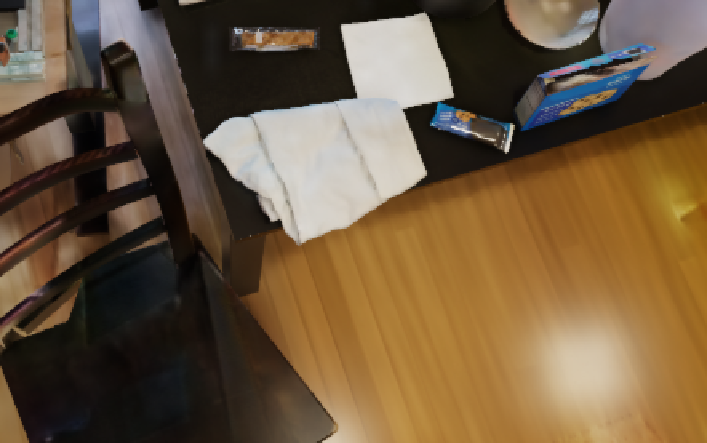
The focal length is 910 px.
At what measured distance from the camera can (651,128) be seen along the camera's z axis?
2.462 meters

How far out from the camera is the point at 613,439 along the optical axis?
220.4 cm

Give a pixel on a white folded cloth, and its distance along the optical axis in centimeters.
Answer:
[338, 160], 148.4 centimeters

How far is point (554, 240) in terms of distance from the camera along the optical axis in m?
2.333

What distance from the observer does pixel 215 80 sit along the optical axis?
60.02 inches

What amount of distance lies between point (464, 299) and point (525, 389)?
10.16 inches

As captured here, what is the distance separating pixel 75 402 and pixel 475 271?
105.2cm

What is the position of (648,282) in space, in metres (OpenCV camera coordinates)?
(0.748, 0.154, 2.332)

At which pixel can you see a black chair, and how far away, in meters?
[160, 389], 1.663 meters

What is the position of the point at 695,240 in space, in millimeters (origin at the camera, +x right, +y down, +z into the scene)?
(883, 50, 2382)

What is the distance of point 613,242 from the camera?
235.2cm

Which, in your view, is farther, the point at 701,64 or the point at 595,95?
the point at 701,64

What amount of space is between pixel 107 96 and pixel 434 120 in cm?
55.8

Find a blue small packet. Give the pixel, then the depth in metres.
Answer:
(501, 135), 1.546 metres

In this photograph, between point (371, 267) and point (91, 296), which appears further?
point (371, 267)

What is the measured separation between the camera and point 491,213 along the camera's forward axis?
233.3 centimetres

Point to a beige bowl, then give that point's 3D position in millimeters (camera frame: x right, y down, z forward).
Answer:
[557,3], at (365, -390, 1643)

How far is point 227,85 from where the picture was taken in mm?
1525

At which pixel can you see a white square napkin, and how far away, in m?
(402, 71), 1.571 m

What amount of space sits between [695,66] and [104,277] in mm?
1148

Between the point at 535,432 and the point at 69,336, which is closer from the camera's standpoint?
the point at 69,336

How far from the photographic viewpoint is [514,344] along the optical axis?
2.240 m
